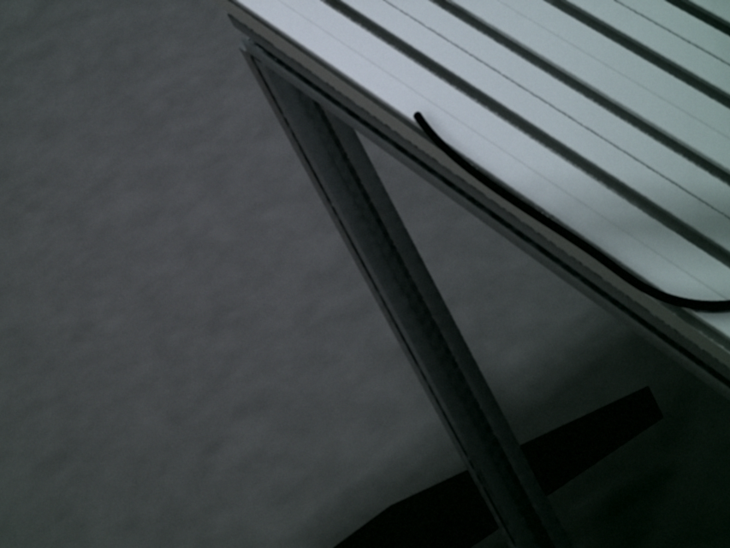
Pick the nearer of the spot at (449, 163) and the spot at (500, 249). The spot at (449, 163)
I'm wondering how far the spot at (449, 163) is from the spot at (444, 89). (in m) 0.06 meters
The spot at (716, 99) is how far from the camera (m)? 1.93 meters
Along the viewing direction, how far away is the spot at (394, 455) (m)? 2.96 meters
